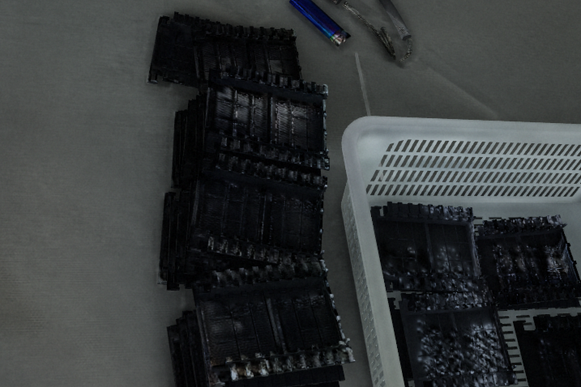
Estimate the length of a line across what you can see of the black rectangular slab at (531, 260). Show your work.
Actual size ≈ 9.3 cm
Opposite edges: (526, 218), (536, 302)
Size in the image = sqrt((536 - 526)^2 + (302 - 218)^2) = 85 px
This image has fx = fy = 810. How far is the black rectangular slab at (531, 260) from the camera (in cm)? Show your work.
Depth = focal length * actual size / size in the image = 810 * 9.3 / 85 = 88.6 cm
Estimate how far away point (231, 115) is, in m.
0.77
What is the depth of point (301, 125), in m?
0.78
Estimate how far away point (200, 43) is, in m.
0.89
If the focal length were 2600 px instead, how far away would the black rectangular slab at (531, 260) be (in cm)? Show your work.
Depth = focal length * actual size / size in the image = 2600 * 9.3 / 85 = 284.5 cm
